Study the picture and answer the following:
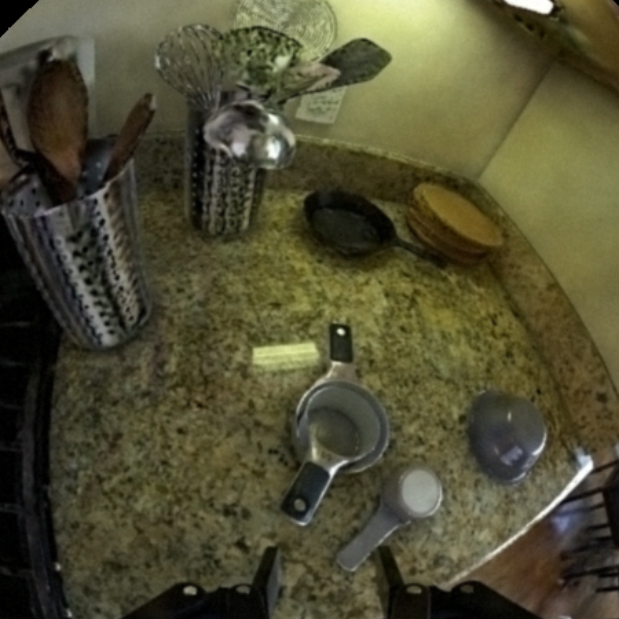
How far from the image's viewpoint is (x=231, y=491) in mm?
233

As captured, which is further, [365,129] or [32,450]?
[365,129]

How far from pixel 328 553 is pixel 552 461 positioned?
0.372 metres

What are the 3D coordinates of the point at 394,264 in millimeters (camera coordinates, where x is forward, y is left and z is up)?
(481, -134, 73)

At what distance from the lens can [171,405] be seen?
0.267 metres

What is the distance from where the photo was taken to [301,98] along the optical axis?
0.419m

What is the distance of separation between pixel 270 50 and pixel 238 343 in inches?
13.62

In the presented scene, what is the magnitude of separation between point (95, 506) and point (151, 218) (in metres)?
0.388

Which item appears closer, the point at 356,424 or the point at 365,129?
the point at 356,424

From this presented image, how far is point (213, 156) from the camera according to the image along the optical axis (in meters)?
0.323

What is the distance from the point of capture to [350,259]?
459 mm

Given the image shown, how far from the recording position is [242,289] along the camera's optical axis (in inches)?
14.72

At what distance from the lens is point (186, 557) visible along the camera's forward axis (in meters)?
0.185

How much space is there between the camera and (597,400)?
34.1cm

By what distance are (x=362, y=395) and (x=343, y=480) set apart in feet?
0.283

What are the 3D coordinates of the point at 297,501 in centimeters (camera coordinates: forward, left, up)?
(18.8, 1.0, -13.5)

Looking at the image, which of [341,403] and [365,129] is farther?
[365,129]
